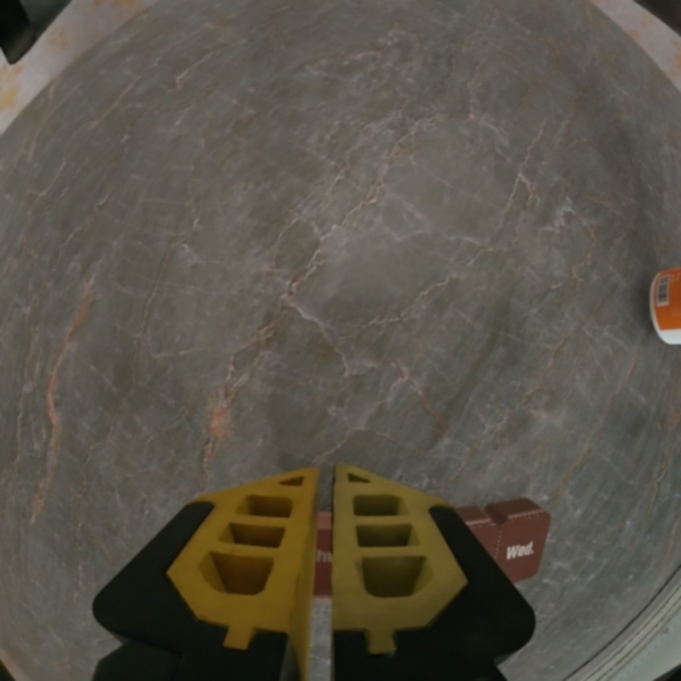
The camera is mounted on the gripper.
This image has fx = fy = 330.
Q1. Tell me the distance from the camera to pixel (267, 511). (Unit: cm) Number only.
A1. 6.9

Q2. Estimate, in the real 3D scene, the distance from pixel (24, 528) to pixel (461, 132). (Unit: cm) Number only.
A2. 38.6

Q3. How far does the camera sit from pixel (461, 132)? (Unit: cm) Number only.
A3. 14.7

Q4. From where this photo was taken, how far away is pixel (24, 528)? (Unit: cm) Number only.
A4. 13.5

Q5. Has pixel (102, 327) got more than 10 cm of space between it and the camera?
A5. Yes.

Q6. Based on this photo, what's the distance between pixel (102, 327) and pixel (69, 77)? (Unit: cm) Number only.
A6. 24.2

Q7. What's the z-distance of pixel (69, 77) from the camera? (Unit: cm) Number only.
A7. 15.1

Q8. Say the depth of pixel (338, 262). (Unit: cm) Number only.
A8. 14.4

